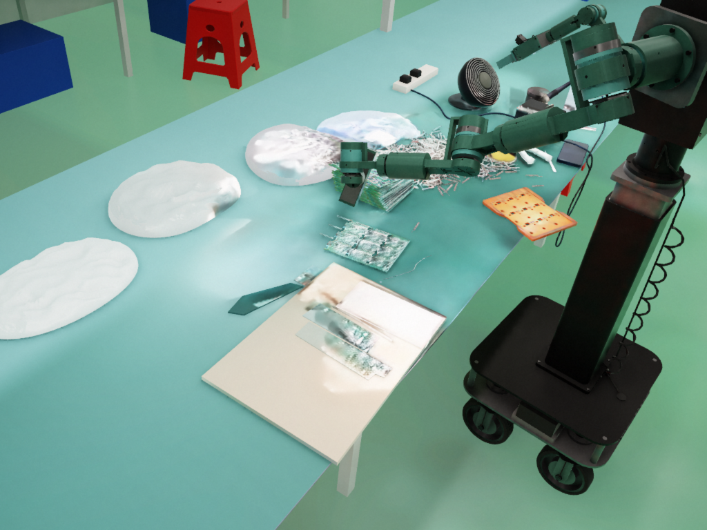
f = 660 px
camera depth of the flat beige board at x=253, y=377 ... 135cm
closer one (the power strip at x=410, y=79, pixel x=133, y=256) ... Pixel x=133, y=256
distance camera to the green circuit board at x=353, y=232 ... 177cm
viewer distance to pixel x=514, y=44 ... 305cm
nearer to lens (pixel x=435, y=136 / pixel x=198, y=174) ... Pixel x=198, y=174
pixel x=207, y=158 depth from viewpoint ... 203cm
